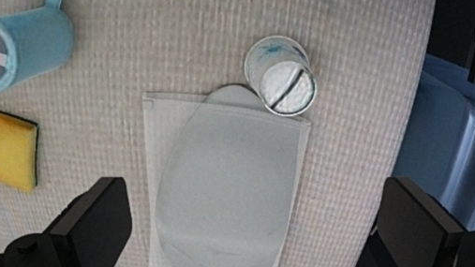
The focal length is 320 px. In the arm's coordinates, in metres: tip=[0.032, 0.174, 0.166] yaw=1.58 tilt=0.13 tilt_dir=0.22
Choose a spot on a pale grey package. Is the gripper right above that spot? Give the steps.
Pale grey package: pixel (201, 156)
Where the gripper would land: (243, 61)
Error right in the picture ≈ -0.045 m
Error up in the picture ≈ -0.094 m
Picture right, in the arm's axes = (cos(yaw), sin(yaw)) = (cos(1.58), sin(1.58)) = (-0.009, 1.000)
Picture up, in the arm's axes = (-sin(yaw), cos(yaw)) = (-1.000, -0.009)
Move = error right × picture right + error up × picture up = -0.045 × (-0.009, 1.000) + (-0.094) × (-1.000, -0.009) = (0.094, -0.044) m
Goal = tip + move = (0.032, 0.174) + (0.094, -0.044) = (0.126, 0.130) m
Distance to move = √(0.094² + (-0.044)²) = 0.104 m
Lined up (within 0.02 m)? 0.104 ≥ 0.02, so no
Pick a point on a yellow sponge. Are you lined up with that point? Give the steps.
Yellow sponge: pixel (7, 168)
Where the gripper would land: (243, 61)
Error right in the picture ≈ -0.315 m
Error up in the picture ≈ -0.109 m
Picture right, in the arm's axes = (cos(yaw), sin(yaw)) = (cos(1.58), sin(1.58)) = (-0.009, 1.000)
Picture up, in the arm's axes = (-sin(yaw), cos(yaw)) = (-1.000, -0.009)
Move = error right × picture right + error up × picture up = -0.315 × (-0.009, 1.000) + (-0.109) × (-1.000, -0.009) = (0.112, -0.314) m
Goal = tip + move = (0.032, 0.174) + (0.112, -0.314) = (0.144, -0.140) m
Distance to move = √(0.112² + (-0.314)²) = 0.333 m
Lined up (within 0.02 m)? 0.333 ≥ 0.02, so no
